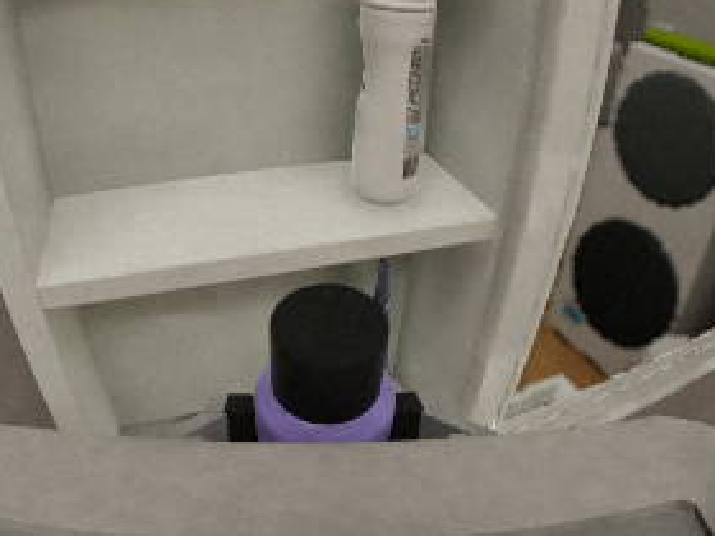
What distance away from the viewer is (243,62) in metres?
0.304

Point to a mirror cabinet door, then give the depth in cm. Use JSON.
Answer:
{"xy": [611, 299], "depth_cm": 39.7}

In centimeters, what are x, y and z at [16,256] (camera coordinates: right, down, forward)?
(-15.5, -0.4, 21.8)

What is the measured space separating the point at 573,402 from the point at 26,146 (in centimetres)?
46.1

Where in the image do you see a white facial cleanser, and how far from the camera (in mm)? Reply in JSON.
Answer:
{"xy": [404, 14], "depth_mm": 250}

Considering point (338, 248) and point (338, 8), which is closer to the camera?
point (338, 248)

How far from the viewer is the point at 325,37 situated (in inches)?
12.32

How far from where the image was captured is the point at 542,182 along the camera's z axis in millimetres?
289

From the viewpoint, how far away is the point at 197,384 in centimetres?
43.3

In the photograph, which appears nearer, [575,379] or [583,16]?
[583,16]

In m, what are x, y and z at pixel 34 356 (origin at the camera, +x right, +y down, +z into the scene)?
(-0.167, 0.047, 0.251)

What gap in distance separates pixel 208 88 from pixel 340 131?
0.304 ft

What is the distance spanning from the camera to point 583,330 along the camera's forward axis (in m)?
0.403

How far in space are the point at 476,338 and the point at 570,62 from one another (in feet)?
0.635

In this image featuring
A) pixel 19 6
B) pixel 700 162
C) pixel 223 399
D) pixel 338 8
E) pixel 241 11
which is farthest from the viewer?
pixel 700 162

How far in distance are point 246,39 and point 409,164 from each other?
11.9 cm

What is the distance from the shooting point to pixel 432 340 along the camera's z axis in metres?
0.425

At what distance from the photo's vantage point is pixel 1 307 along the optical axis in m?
0.337

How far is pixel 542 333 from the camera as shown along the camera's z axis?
38.0 centimetres
